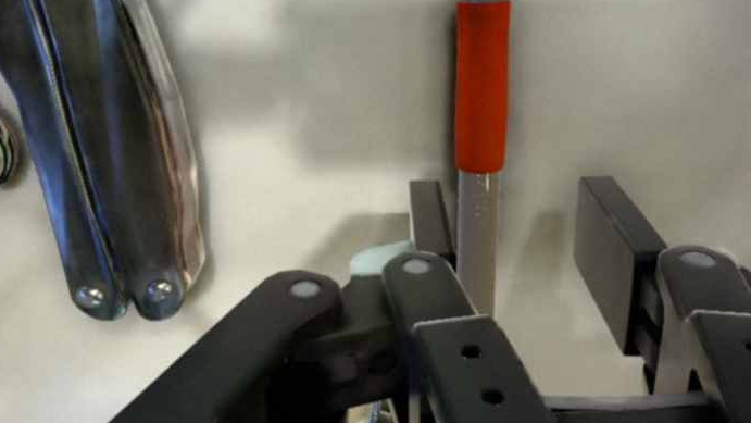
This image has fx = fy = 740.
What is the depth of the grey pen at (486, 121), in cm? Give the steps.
Physical span ≈ 1.2 cm
Edge pixels: (455, 121), (507, 121)
Apparent span = 507 − 455 = 52 px
Distance from the camera = focal length × physical span / apparent span = 740 × 1.2 / 52 = 17.1 cm
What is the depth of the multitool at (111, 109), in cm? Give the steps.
Physical span ≈ 3.5 cm
Edge pixels: (27, 139), (177, 87)
Apparent span = √((177 − 27)² + (139 − 87)²) = 159 px
Distance from the camera = focal length × physical span / apparent span = 740 × 3.5 / 159 = 16.3 cm
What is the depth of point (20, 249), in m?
0.196
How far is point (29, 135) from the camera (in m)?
0.166
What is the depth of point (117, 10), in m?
0.151
